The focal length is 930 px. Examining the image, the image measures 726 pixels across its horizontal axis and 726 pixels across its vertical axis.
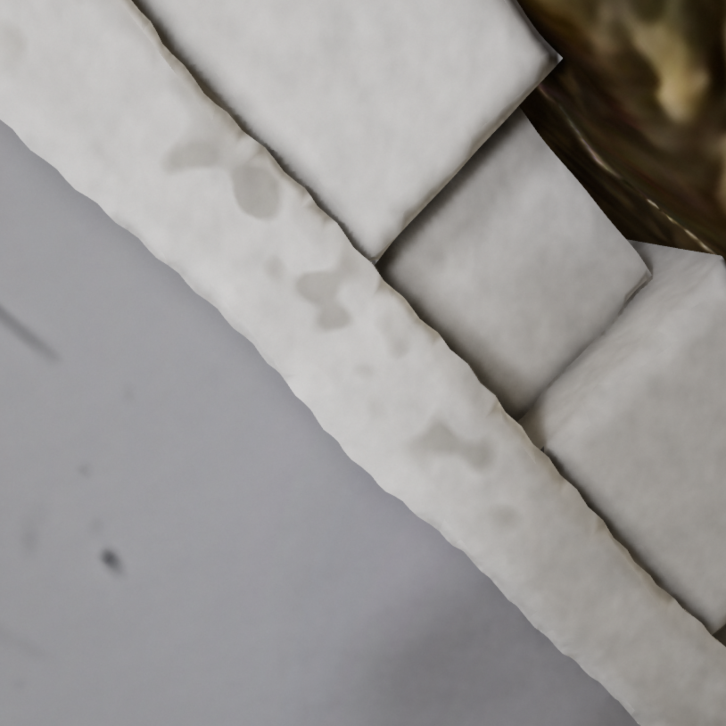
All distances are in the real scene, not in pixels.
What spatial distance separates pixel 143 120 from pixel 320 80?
0.077 feet

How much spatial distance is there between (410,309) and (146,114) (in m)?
0.043

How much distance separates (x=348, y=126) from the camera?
0.124 m

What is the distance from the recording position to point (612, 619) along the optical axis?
0.146 m

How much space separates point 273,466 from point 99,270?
0.162 ft

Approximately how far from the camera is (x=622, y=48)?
0.124 metres

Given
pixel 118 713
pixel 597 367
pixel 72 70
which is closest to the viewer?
pixel 72 70

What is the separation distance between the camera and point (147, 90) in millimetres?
115

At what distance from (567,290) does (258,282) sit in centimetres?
5.3

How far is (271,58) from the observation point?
0.394 ft

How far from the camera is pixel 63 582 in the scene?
17.4 centimetres

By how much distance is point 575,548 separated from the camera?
0.142 metres

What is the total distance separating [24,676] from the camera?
0.580 feet

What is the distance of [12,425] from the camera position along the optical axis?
6.53 inches

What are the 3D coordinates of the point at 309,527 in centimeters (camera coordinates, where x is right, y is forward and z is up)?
(-1.1, 18.3, -3.3)

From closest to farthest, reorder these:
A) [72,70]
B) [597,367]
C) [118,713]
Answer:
1. [72,70]
2. [597,367]
3. [118,713]

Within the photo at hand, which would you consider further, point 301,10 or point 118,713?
point 118,713

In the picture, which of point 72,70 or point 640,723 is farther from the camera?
point 640,723

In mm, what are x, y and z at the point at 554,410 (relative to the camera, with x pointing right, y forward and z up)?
(30, 148, -8)

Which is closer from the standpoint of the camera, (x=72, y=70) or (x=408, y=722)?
(x=72, y=70)

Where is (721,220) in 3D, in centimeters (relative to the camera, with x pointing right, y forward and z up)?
(4.9, 13.5, 2.0)

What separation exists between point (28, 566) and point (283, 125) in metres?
0.101
